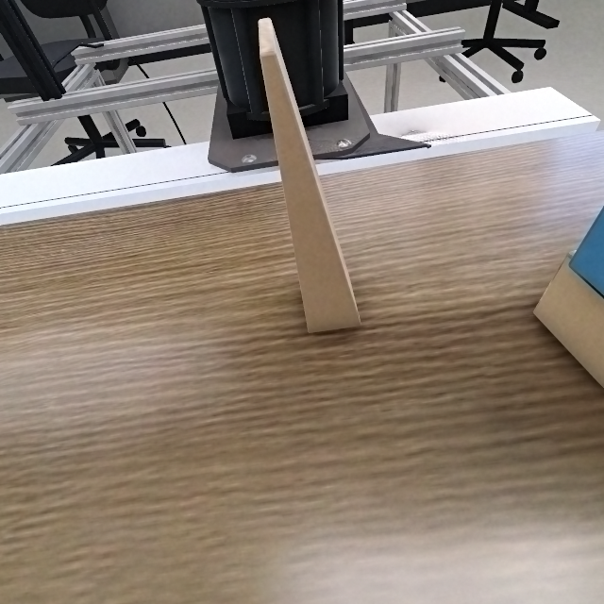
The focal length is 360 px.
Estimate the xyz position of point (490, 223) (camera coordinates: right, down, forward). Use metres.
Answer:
(0.086, -0.036, 0.164)

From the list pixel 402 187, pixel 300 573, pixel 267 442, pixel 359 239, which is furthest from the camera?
pixel 402 187

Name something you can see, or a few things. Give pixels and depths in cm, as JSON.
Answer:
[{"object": "thin wooden triangle", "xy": [303, 187], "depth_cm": 8.8}]

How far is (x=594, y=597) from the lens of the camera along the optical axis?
8.1 centimetres

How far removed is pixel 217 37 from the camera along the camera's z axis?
0.23m

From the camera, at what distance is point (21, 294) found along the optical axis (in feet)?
0.56

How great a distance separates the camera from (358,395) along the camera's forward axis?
11.8cm

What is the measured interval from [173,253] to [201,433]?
9.5 cm

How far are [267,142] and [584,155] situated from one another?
190mm

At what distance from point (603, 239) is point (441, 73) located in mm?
408

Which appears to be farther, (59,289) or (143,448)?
(59,289)

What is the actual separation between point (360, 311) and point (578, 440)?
3.01 inches

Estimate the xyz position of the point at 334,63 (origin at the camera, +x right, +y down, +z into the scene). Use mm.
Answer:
(22, -164, 246)

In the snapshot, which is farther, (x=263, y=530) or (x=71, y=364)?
(x=71, y=364)

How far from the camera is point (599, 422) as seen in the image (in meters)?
0.10

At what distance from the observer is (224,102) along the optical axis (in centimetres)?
31.3

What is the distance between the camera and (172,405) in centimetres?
12.3

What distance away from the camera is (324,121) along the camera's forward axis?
0.26 meters
